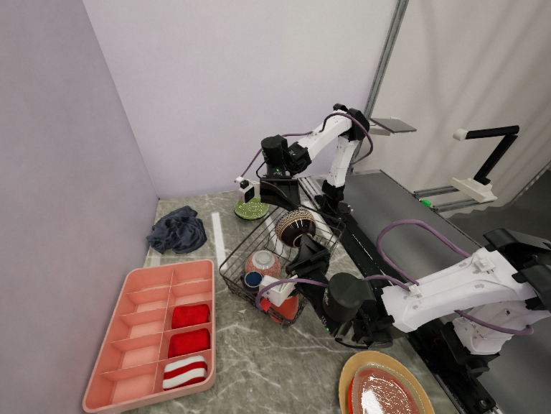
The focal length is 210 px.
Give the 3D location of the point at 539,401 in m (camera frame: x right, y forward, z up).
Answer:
(0.610, 0.491, -0.449)

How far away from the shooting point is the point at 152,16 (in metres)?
0.644

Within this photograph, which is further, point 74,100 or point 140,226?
point 140,226

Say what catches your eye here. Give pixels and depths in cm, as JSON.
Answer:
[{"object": "dark blue cloth", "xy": [168, 228], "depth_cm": 76.4}, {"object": "pink divided organizer box", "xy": [123, 348], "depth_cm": 50.9}, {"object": "red folded cloth", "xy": [200, 338], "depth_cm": 50.4}, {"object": "black wire dish rack", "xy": [282, 316], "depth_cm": 49.6}]

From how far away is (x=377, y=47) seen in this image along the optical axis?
2.942ft

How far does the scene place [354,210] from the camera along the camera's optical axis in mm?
996

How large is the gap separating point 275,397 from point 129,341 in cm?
35.7

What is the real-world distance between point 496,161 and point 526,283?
1108mm

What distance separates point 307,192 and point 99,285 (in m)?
0.864

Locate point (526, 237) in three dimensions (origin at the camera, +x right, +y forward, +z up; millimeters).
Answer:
(357, 303, -43)

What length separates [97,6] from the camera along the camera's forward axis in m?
0.599

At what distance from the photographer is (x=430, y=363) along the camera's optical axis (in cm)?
53.8

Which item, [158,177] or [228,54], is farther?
[158,177]

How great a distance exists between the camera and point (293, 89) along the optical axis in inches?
35.49

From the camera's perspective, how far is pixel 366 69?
0.941 metres

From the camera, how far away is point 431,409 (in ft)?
1.477

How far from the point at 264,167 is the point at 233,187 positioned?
19.4 cm

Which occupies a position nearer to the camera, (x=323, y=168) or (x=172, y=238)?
(x=172, y=238)
